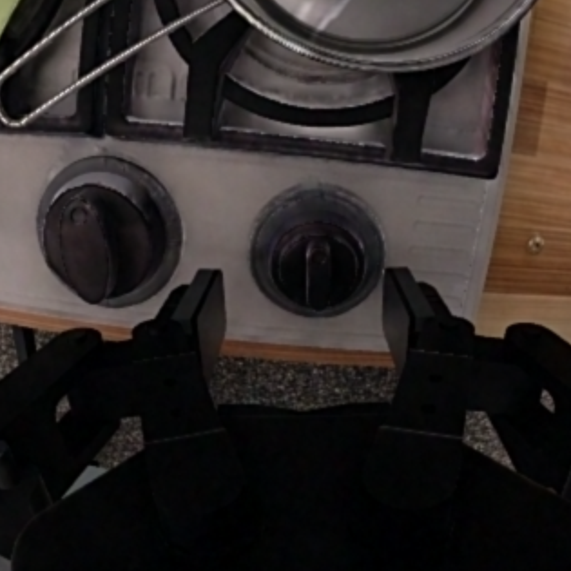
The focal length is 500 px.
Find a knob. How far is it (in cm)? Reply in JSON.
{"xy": [301, 247], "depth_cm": 16.5}
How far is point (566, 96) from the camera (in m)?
0.184
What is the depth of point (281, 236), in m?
0.169
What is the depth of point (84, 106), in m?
0.150
